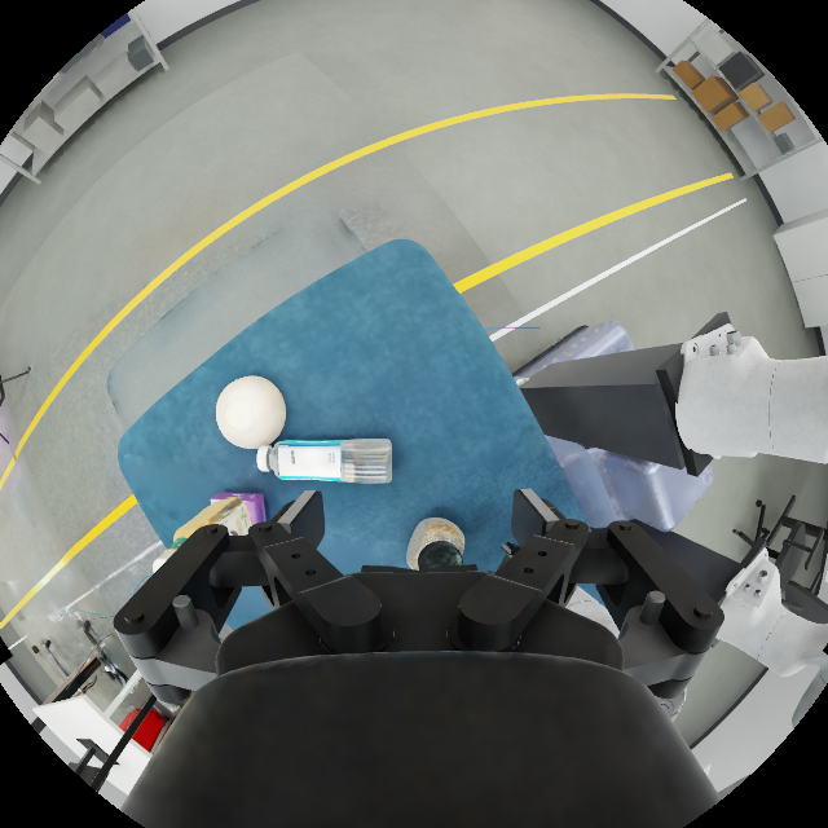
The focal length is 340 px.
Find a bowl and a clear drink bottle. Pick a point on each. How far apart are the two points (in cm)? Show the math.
Bowl: pixel (260, 417), depth ≈ 45.0 cm
Clear drink bottle: pixel (361, 465), depth ≈ 46.1 cm
Offset in the image plane ≈ 16.0 cm
Depth offset = 46.1 − 45.0 = 1.1 cm
Distance = √(offset in the image plane² + depth offset²) = √(16.0² + 1.1²) = 16.0 cm
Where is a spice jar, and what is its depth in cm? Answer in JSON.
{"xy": [437, 529], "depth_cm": 47.1}
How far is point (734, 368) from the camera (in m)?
0.27
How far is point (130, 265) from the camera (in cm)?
108.0
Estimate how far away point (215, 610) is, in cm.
7.6
